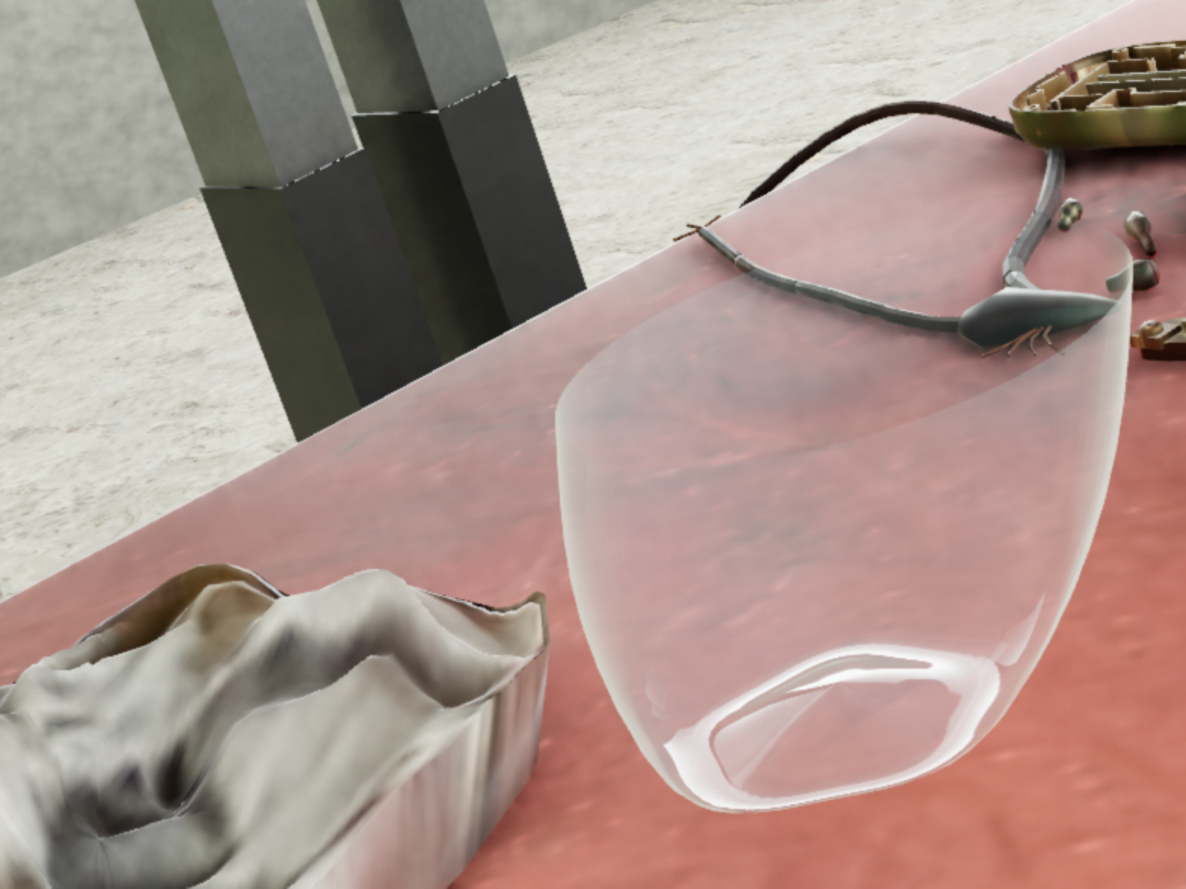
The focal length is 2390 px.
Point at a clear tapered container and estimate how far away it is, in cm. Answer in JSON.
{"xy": [875, 586], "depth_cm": 33.8}
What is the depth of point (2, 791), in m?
0.388
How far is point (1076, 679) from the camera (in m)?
0.384
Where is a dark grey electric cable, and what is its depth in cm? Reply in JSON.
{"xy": [880, 110], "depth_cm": 70.8}
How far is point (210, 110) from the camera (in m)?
1.127
